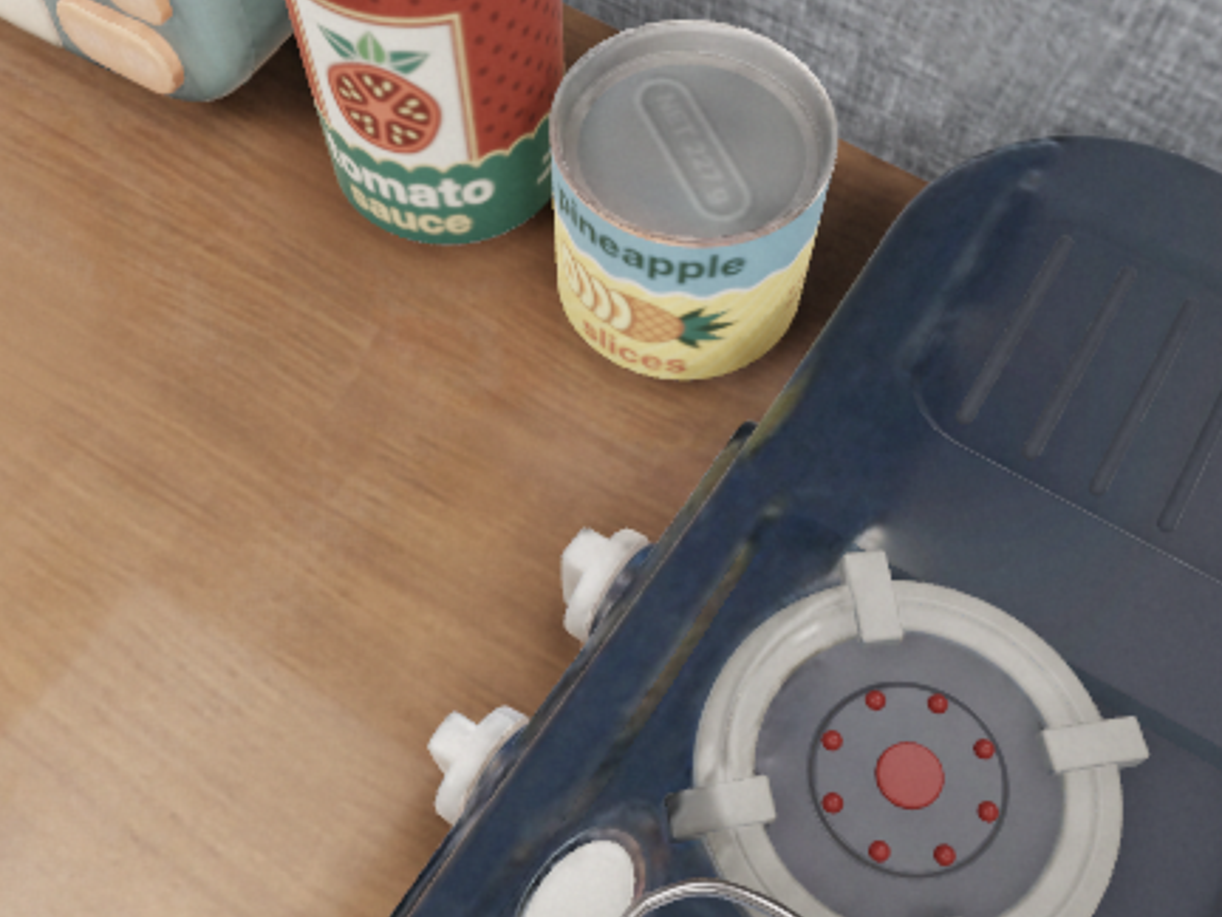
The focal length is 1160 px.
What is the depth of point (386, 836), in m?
0.258
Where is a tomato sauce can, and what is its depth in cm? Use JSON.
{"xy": [397, 103], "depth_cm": 27.1}
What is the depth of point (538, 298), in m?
0.312
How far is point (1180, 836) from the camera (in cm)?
22.2
